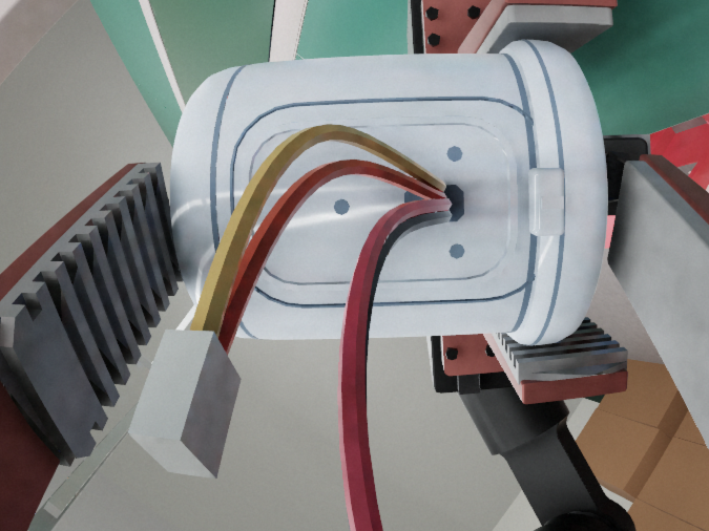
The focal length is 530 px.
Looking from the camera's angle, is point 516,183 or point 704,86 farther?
point 704,86

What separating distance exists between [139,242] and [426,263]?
0.134 feet

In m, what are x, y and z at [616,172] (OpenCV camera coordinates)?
(0.076, -0.027, 0.140)

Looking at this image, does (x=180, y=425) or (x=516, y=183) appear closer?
(x=180, y=425)

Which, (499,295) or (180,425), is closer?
(180,425)

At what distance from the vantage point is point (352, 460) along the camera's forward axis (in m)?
0.03

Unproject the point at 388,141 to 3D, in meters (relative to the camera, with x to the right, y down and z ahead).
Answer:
(0.004, -0.017, 0.071)

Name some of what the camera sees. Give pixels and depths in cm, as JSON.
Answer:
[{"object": "white cylinder", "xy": [414, 241], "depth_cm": 7.2}]

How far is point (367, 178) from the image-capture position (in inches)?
2.79

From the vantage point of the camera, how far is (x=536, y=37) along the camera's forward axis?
8.3 centimetres

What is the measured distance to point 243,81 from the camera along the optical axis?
7.9 cm

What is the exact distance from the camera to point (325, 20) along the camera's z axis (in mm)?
520

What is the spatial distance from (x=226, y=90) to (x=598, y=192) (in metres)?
0.06

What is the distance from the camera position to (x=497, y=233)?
0.07m

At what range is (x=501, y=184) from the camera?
6.9 centimetres

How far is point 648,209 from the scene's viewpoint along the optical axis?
0.204 ft

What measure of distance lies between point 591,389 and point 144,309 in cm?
7.3

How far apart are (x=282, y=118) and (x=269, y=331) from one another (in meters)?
0.03
